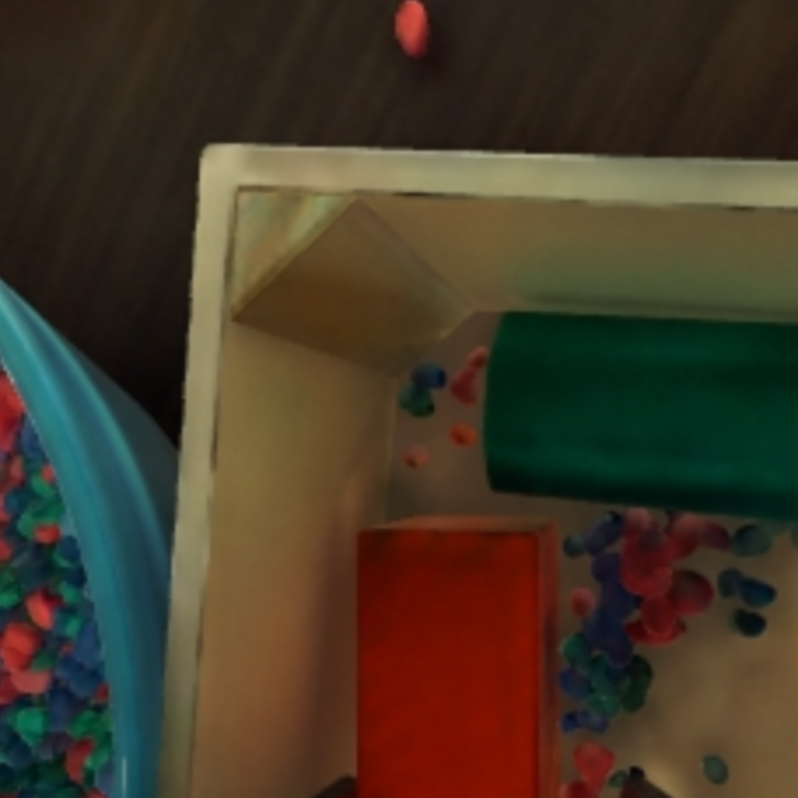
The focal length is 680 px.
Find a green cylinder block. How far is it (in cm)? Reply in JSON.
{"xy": [589, 393], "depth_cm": 9.9}
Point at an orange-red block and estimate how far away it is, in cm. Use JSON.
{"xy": [495, 757], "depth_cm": 10.1}
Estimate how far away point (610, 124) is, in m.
0.126
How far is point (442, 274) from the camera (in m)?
0.104
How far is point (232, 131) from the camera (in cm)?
14.1
